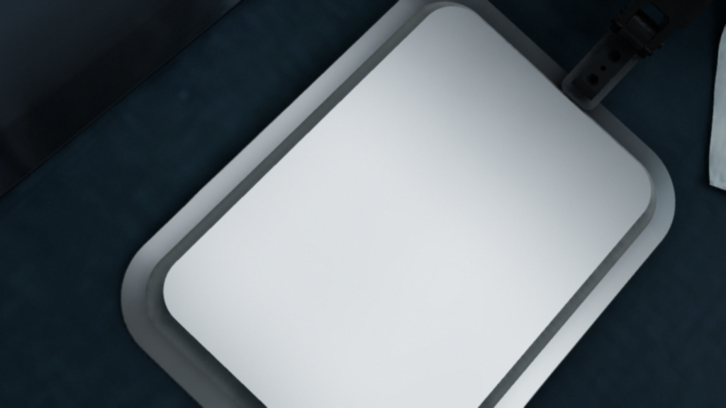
### Estimate how far from the lens the spot at pixel [17, 363] is. Answer in cm.
47.4 centimetres

### Compute the depth of the spot at pixel [326, 181] in camera coordinates. Answer in cm.
50.7 centimetres

### What's the depth of the spot at pixel [254, 323] in this frame in cm?
48.4 centimetres

### I want to know how far the spot at pixel [188, 371] is from the camera. Answer in cm.
48.6 centimetres

### What is the distance between the camera and the spot at pixel [478, 66] in cm?
53.7 centimetres

### From this vantage point, how far off is the spot at pixel [584, 325] in cm?
52.5 centimetres

### What is the depth value of the spot at pixel [572, 137] in cm?
53.5 centimetres

